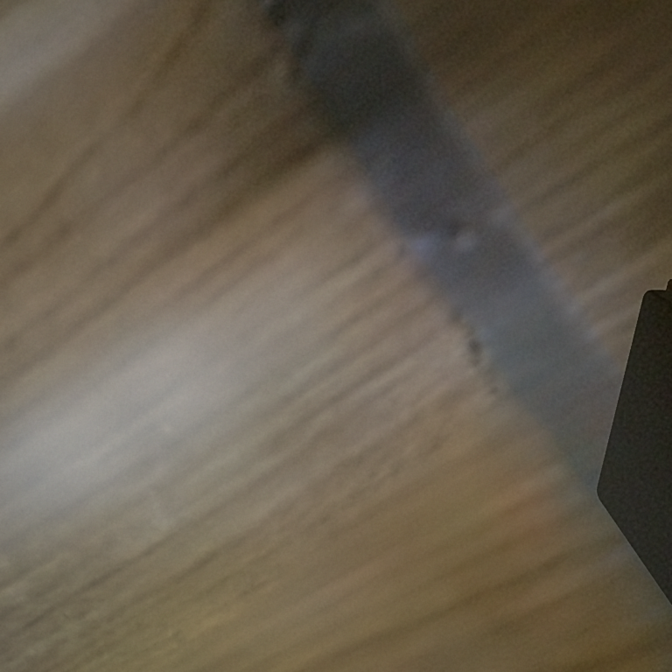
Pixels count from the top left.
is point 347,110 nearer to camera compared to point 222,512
Yes.
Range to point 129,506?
Depth: 13.4 cm.
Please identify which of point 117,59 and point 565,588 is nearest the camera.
It's point 117,59.
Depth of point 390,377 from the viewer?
Estimated at 12.6 cm.
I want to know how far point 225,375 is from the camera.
Roughly 12.6 cm.
